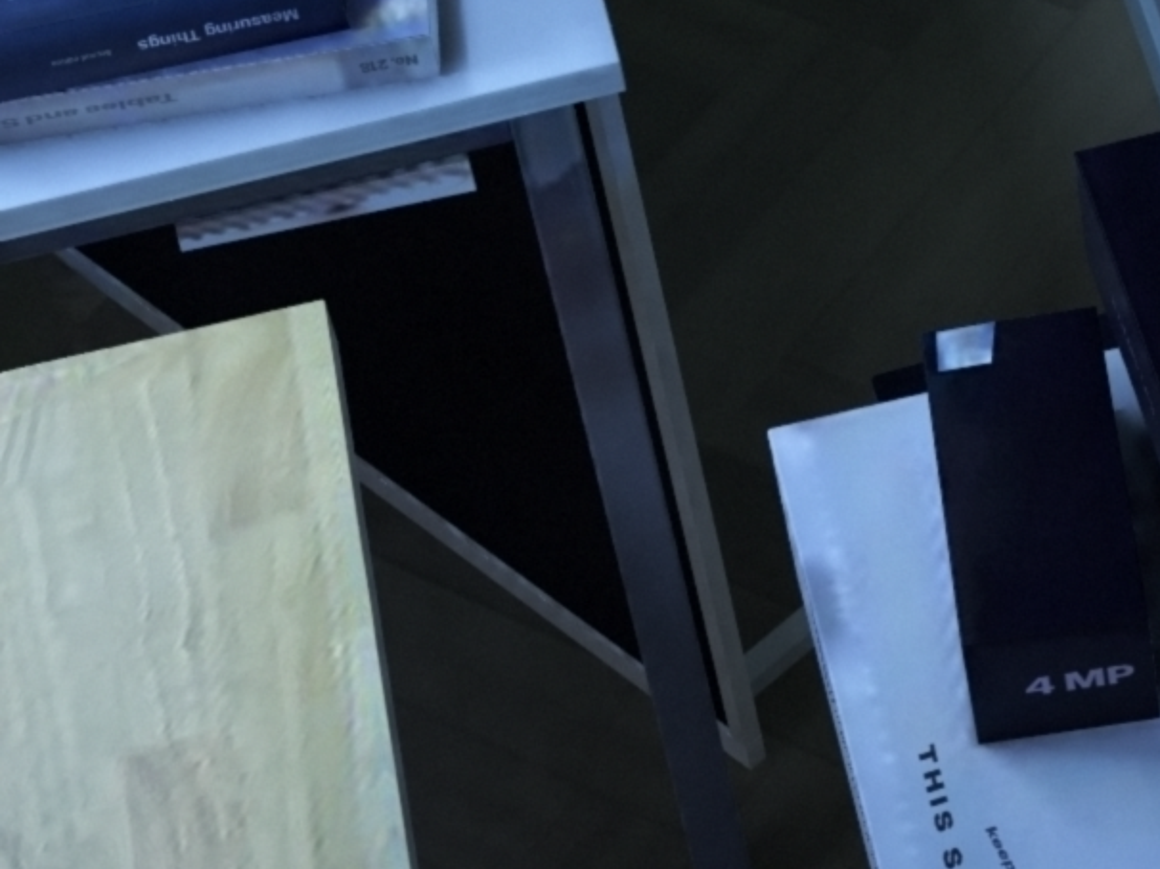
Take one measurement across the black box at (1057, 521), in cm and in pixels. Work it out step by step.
Real span ≈ 8.7 cm
Edges: (947, 538), (1130, 511)
Span in the image = √((1130 - 947)² + (538 - 511)²) = 185 px
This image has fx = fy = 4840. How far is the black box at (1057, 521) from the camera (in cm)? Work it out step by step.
Depth = focal length · real span / span in the image = 4840 · 8.7 / 185 = 227.6 cm
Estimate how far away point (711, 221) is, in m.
3.329
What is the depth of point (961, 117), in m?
3.361
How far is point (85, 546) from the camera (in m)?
2.273
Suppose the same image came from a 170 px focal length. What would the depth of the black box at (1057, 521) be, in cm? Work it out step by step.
Depth = focal length · real span / span in the image = 170 · 8.7 / 185 = 8.0 cm
